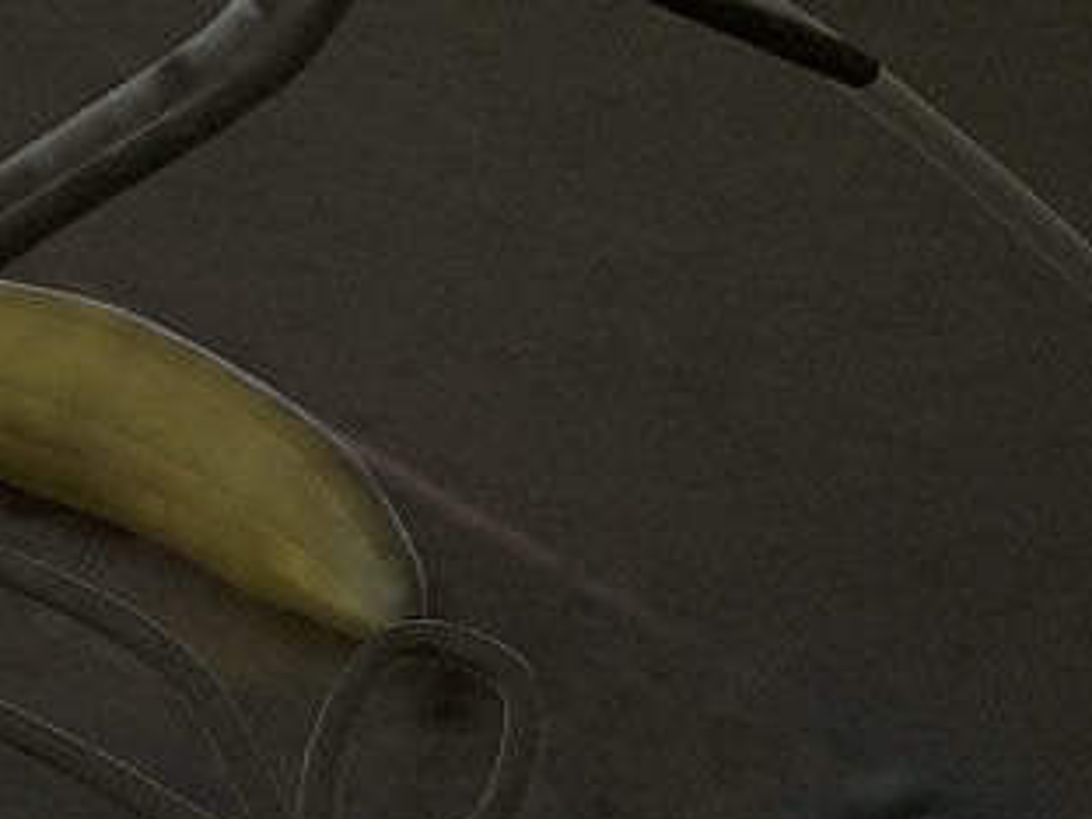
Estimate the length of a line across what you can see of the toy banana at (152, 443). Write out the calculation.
Actual span ≈ 4.0 cm
Endpoints: (125, 524), (188, 339)
Apparent span = √((188 - 125)² + (524 - 339)²) = 195 px
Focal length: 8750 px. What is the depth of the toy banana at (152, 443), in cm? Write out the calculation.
Depth = focal length · actual span / apparent span = 8750 · 4.0 / 195 = 179.5 cm
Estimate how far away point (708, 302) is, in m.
1.918
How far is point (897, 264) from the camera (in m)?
1.945
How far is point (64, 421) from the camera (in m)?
1.784
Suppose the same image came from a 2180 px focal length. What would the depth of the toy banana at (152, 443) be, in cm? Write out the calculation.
Depth = focal length · actual span / apparent span = 2180 · 4.0 / 195 = 44.7 cm
